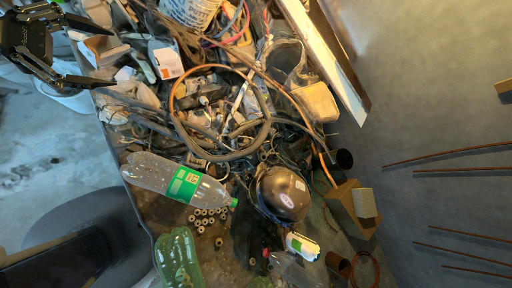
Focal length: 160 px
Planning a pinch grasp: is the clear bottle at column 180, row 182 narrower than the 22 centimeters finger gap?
yes

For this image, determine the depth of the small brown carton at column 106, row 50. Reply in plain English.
The distance between the lens and the small brown carton at column 106, row 50 is 48.7 centimeters.

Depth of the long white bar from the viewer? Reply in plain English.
The depth of the long white bar is 54.5 centimeters.

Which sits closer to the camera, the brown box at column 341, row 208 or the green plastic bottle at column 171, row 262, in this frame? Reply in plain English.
When the brown box at column 341, row 208 and the green plastic bottle at column 171, row 262 are compared by distance to the camera, the closer is the green plastic bottle.

